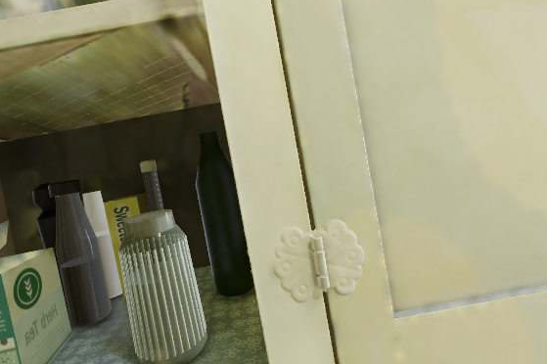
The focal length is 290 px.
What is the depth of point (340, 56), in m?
0.189
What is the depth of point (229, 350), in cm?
26.6
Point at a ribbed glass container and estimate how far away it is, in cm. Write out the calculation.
Position in the image: (171, 299)
Endpoints: (128, 307), (198, 292)
Span in the image = sqrt((198 - 128)^2 + (307 - 292)^2) = 72 px
Actual span ≈ 6.4 cm
Distance from the camera = focal length * actual span / span in the image = 290 * 6.4 / 72 = 25.8 cm
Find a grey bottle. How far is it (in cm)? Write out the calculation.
Position in the image: (72, 259)
Endpoints: (63, 181), (92, 323)
Span in the image = sqrt((92 - 63)^2 + (323 - 181)^2) = 145 px
Actual span ≈ 18.4 cm
Distance from the camera = focal length * actual span / span in the image = 290 * 18.4 / 145 = 36.8 cm
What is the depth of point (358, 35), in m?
0.195
